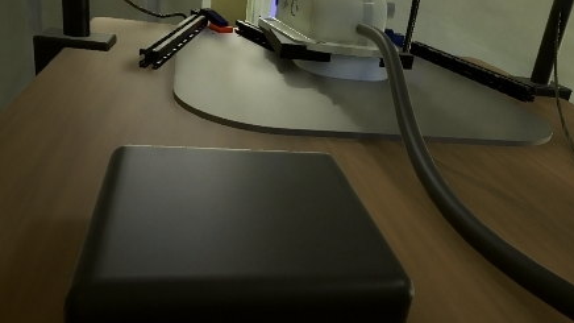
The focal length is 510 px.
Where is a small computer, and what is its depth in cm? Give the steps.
Position in the image: (304, 284)
Endpoints: (72, 271), (406, 271)
Span in the image = 406 − 72 = 334 px
Actual span ≈ 10.9 cm
Distance from the camera = focal length × actual span / span in the image = 510 × 10.9 / 334 = 16.6 cm
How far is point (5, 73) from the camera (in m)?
1.33
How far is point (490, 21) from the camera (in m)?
1.69
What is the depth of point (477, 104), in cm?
61.3
